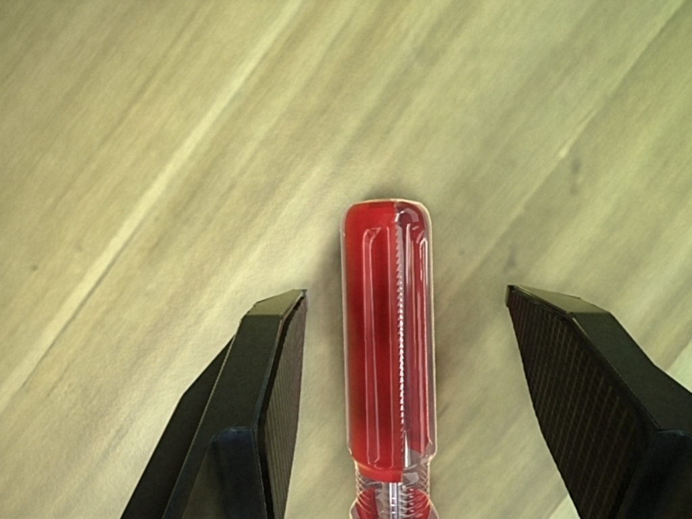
Prompt: What's the spatial distance between the red screwdriver located at <390, 361> and the surface at <66, 488> in cm?
Response: Approx. 10.1 cm

Prompt: Distance of the surface at <474, 431> relative to the surface at <445, 422> in cm?
Response: Approx. 0.8 cm

Prompt: depth from camera for the red screwdriver located at <390, 361>
I need it in cm.
Response: Approx. 10.0 cm

Prompt: How far off is the surface at <66, 488> from whoever took this picture in cm?
Response: Approx. 12.6 cm

Prompt: What's the distance to the surface at <445, 422> from the camera position in cm?
Response: Approx. 12.3 cm

Prompt: Depth of the surface at <371, 72> from the viewer in cm?
Response: Approx. 12.0 cm

Prompt: please estimate depth for the surface at <396, 470>
I need it in cm.
Response: Approx. 10.1 cm

